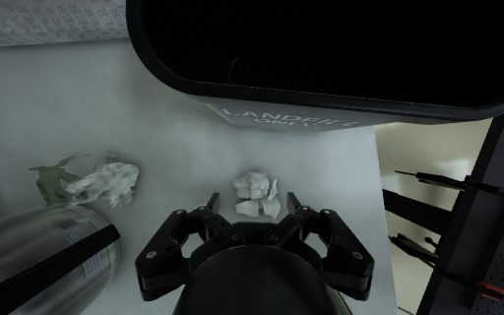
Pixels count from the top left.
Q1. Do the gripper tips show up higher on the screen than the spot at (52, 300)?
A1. Yes.

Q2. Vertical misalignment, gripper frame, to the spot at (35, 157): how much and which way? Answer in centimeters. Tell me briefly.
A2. About 5cm up.

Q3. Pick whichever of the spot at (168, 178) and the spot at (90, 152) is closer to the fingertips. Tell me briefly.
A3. The spot at (168, 178).

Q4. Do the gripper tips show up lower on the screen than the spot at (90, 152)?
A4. Yes.

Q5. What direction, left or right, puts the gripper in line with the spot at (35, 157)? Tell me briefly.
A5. Should be left.

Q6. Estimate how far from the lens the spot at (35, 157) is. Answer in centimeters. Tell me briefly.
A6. Roughly 23cm.

